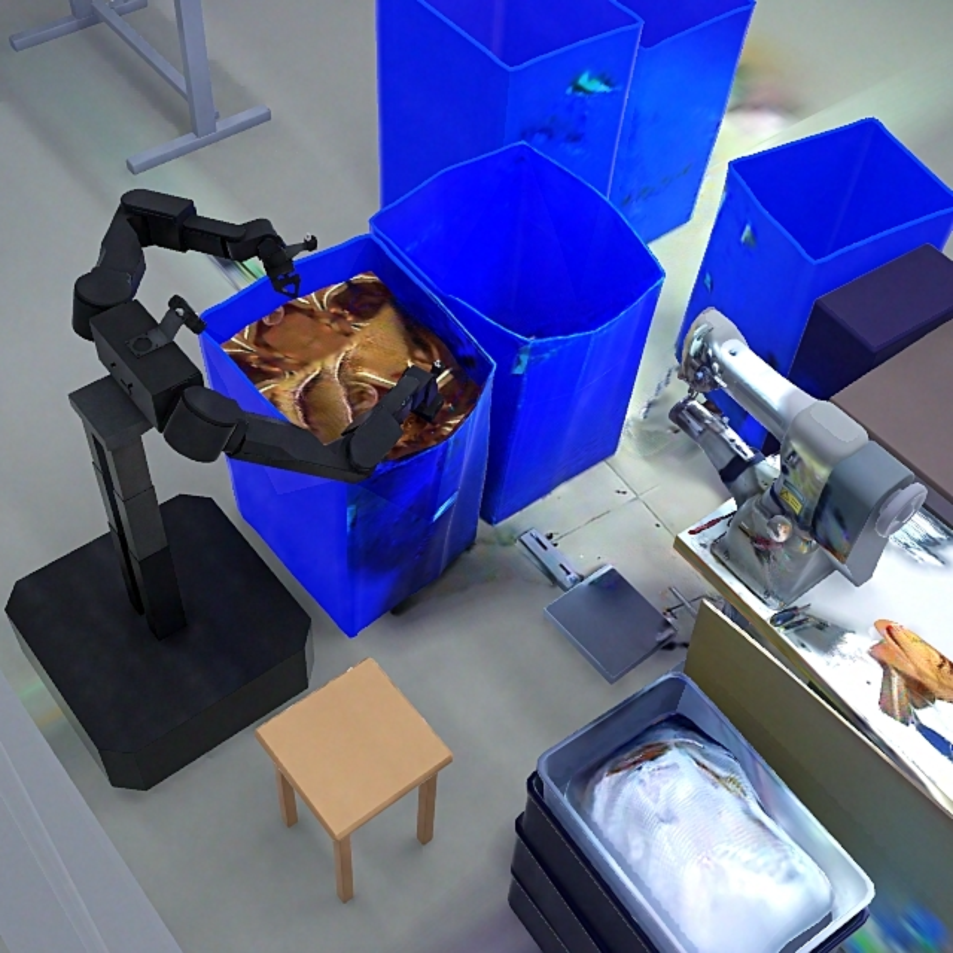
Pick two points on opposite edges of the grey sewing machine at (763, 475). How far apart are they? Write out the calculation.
Physical size ≈ 52.8 cm
Opposite edges: (681, 409), (876, 567)
Apparent size = √((876 − 681)² + (567 − 409)²) = 251 px
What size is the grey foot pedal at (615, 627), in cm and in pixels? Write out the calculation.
Physical size ≈ 29.2 cm
Opposite edges: (574, 586), (646, 658)
Apparent size = √((646 − 574)² + (658 − 586)²) = 102 px
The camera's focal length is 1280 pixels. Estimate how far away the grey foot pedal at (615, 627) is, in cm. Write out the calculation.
Depth = focal length × physical size ÷ apparent size = 1280 × 29.2 ÷ 102 = 366.4 cm
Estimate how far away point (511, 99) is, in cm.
365.4
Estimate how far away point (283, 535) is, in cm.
351.4
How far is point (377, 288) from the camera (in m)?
3.451
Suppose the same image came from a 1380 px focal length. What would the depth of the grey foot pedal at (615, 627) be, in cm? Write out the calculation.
Depth = focal length × physical size ÷ apparent size = 1380 × 29.2 ÷ 102 = 395.1 cm
